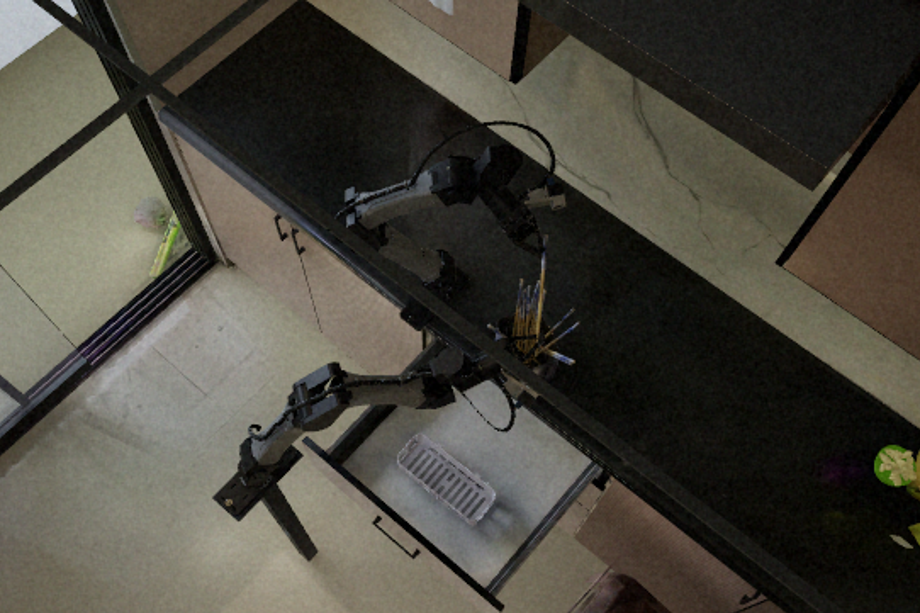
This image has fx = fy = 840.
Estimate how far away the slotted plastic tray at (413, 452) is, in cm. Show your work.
Actual size ≈ 11.2 cm
Edge pixels: (432, 494), (459, 462)
Size in the image = √((459 - 432)² + (494 - 462)²) = 42 px
Distance = focal length · actual size / size in the image = 840 · 11.2 / 42 = 224.0 cm
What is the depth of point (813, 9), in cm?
110.7
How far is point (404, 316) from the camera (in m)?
2.083
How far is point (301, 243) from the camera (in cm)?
238.0
